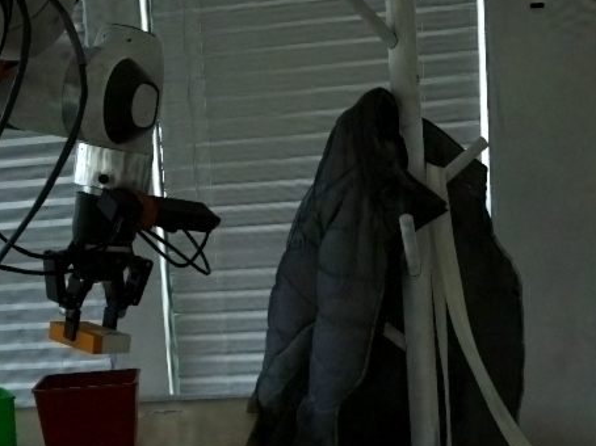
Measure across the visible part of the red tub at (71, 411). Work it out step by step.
Real span: about 12.0 cm
Edges: (39, 419), (137, 411)
Span in pixels = sqrt((137 - 39)^2 + (419 - 411)^2) = 98 px
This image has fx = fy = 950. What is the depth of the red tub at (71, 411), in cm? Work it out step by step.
Distance = focal length * real span / span in pixels = 950 * 12.0 / 98 = 116.3 cm
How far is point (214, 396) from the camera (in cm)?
240.6
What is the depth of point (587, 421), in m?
2.367
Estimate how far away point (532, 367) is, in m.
2.377
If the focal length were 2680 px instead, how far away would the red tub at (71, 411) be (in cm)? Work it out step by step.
Distance = focal length * real span / span in pixels = 2680 * 12.0 / 98 = 328.2 cm
